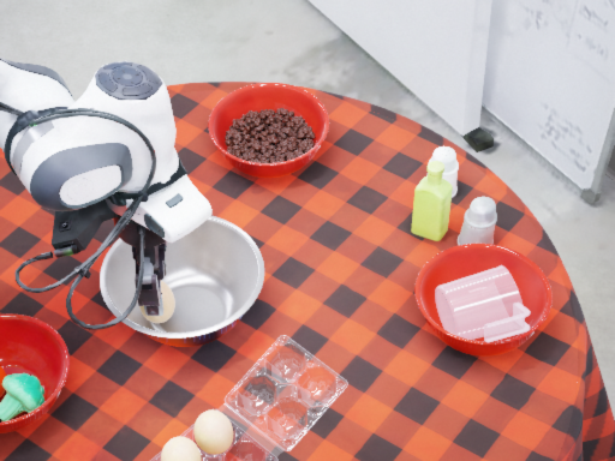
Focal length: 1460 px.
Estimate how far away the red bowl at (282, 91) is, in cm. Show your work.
True size ≈ 16.0 cm
Edge pixels: (209, 130), (327, 130)
Size in pixels = 327 - 209 = 118 px
Distance = focal length × true size / size in pixels = 1460 × 16.0 / 118 = 198.0 cm
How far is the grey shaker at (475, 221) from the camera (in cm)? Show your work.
True size ≈ 4.0 cm
Edge pixels: (463, 219), (494, 224)
Size in pixels = √((494 - 463)² + (224 - 219)²) = 31 px
Distance = focal length × true size / size in pixels = 1460 × 4.0 / 31 = 188.4 cm
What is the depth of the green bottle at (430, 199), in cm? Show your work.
True size ≈ 4.5 cm
Edge pixels: (414, 198), (450, 202)
Size in pixels = √((450 - 414)² + (202 - 198)²) = 36 px
Distance = focal length × true size / size in pixels = 1460 × 4.5 / 36 = 182.5 cm
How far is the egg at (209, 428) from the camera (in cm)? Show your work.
True size ≈ 5.0 cm
Edge pixels: (198, 417), (228, 447)
Size in pixels = √((228 - 198)² + (447 - 417)²) = 42 px
Distance = focal length × true size / size in pixels = 1460 × 5.0 / 42 = 173.8 cm
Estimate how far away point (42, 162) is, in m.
1.503
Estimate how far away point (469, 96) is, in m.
2.986
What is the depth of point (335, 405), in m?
1.719
